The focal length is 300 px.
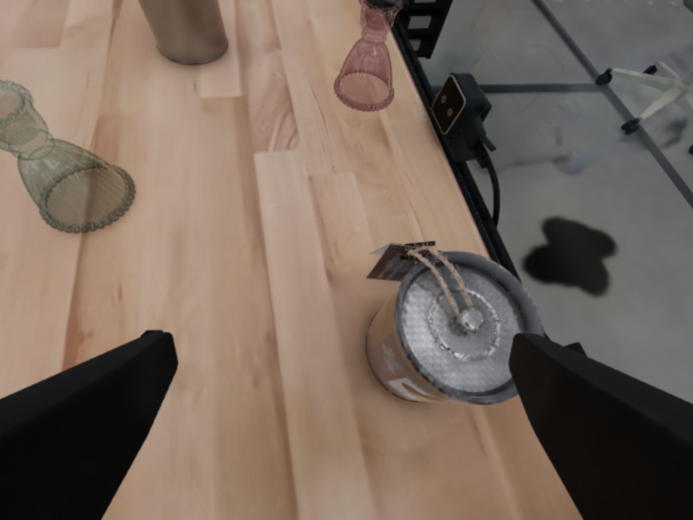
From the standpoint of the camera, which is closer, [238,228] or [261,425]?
[261,425]

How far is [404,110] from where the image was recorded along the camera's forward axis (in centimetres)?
34.2

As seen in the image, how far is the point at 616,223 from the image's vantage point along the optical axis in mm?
1385

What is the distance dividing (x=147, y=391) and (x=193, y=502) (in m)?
0.173

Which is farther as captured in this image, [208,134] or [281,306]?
[208,134]

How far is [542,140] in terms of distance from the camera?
1.557 m

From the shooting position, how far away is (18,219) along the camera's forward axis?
240 millimetres

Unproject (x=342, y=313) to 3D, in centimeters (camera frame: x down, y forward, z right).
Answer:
(4.2, 23.8, -0.3)

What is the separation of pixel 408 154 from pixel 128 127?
0.897ft

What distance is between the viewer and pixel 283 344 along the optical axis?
0.733 feet

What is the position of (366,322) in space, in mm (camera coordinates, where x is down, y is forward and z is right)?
(49, 237, 15)

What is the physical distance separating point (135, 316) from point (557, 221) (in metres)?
1.587

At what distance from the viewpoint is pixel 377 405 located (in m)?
0.213

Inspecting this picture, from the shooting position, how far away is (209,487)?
184mm

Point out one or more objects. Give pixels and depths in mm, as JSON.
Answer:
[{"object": "pink glass candlestick holder", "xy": [359, 83], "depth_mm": 312}, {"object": "silver metal can", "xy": [389, 366], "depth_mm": 177}]

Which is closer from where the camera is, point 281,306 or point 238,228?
point 281,306

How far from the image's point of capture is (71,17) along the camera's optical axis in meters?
0.343

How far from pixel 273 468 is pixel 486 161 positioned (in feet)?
0.979
